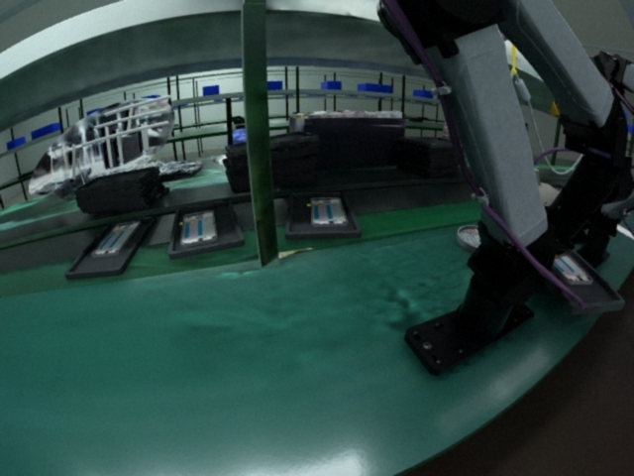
Given the spot at (98, 50) and the spot at (517, 463), return the one farther from the camera. Return JSON.
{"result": "spot at (98, 50)"}
what depth is the spot at (446, 302) at
Report lengths in cm. Return JSON.
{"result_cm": 36.2}
in the picture how much farther away the spot at (397, 142) is than the spot at (525, 147)
Report lengths in cm. Return JSON.
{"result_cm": 90.1}
Determine the distance from the spot at (98, 50) to the spot at (196, 424). Report lengths in cm. Return JSON.
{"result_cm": 66.2}
distance the spot at (446, 302) and the spot at (517, 463)
Report lengths in cm. Return JSON.
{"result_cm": 38.4}
Compute the norm of the vector from the spot at (525, 147) to the spot at (397, 142). Report lengths in cm. Return JSON.
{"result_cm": 97.1}
